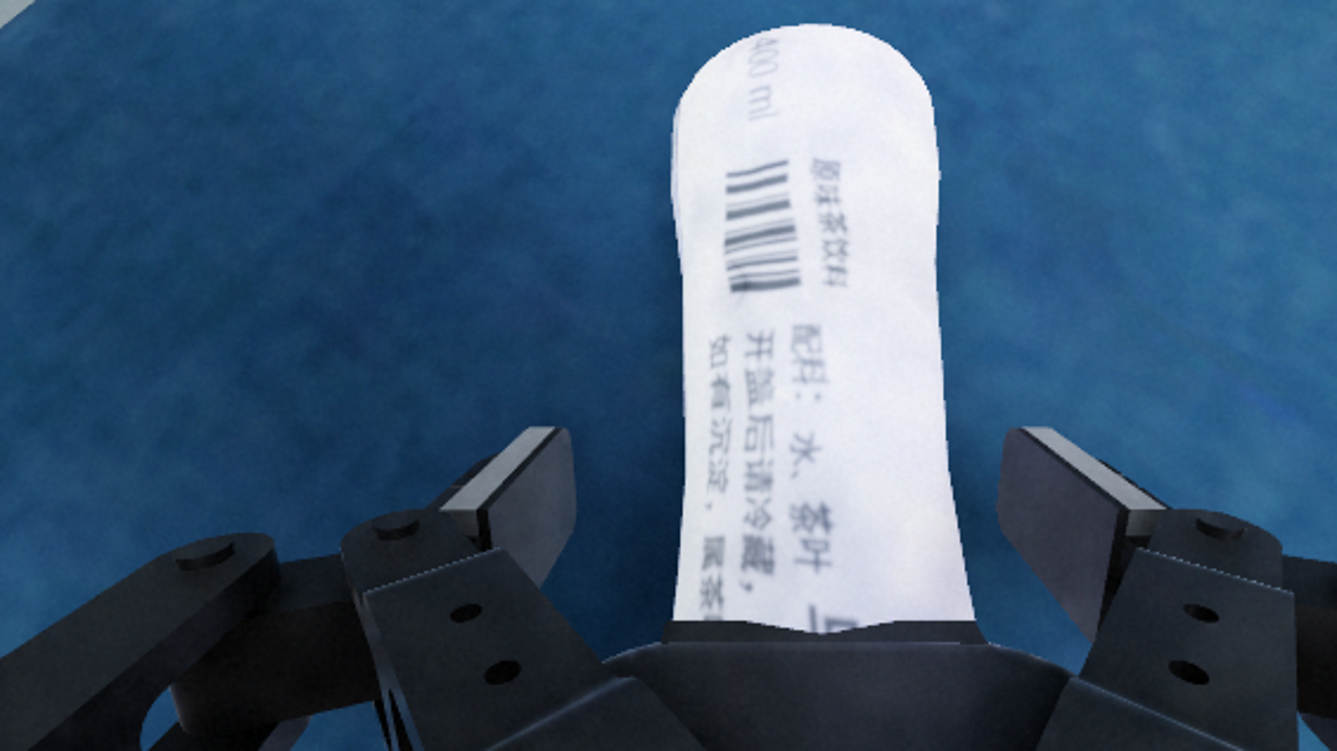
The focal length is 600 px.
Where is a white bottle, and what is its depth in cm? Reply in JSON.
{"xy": [795, 344], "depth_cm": 10.8}
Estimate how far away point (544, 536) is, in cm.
10.3
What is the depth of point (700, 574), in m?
0.108
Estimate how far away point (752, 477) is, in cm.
10.5
